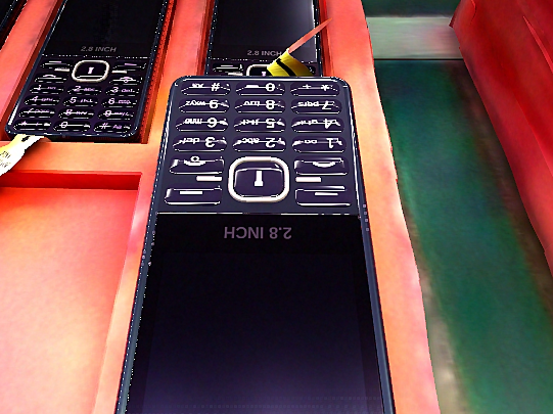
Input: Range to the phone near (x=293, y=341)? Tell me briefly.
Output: Roughly 9.8 centimetres from the viewpoint.
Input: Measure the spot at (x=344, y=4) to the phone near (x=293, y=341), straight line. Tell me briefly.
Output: Approximately 20.1 centimetres.
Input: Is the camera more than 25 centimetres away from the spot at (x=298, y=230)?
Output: No.
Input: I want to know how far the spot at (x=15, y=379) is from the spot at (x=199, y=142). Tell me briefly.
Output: That's roughly 9.3 centimetres.
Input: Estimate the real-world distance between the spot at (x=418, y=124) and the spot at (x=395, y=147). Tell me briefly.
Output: Just about 2.2 centimetres.
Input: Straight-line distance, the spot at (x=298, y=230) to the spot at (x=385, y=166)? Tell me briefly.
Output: Somewhere around 8.2 centimetres.
